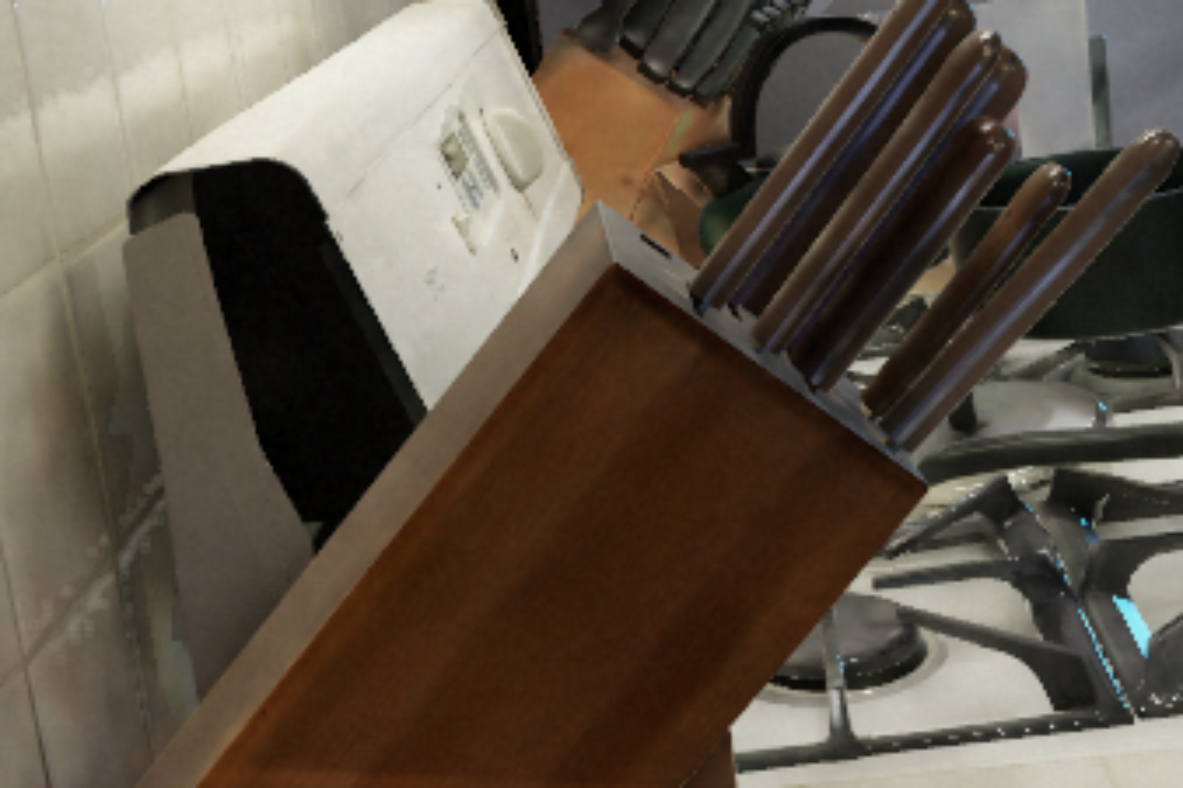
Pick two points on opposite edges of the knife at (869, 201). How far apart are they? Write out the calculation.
Actual size ≈ 11.4 cm
Endpoints: (759, 353), (993, 32)
Size in pixels = √((993 − 759)² + (353 − 32)²) = 397 px
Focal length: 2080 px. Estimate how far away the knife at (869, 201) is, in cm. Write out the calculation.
Distance from the camera = focal length × actual size / size in pixels = 2080 × 11.4 / 397 = 59.7 cm
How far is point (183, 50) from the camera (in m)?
0.975
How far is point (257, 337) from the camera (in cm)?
81.1
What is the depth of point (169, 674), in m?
0.839
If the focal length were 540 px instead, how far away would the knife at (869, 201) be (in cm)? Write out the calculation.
Distance from the camera = focal length × actual size / size in pixels = 540 × 11.4 / 397 = 15.5 cm
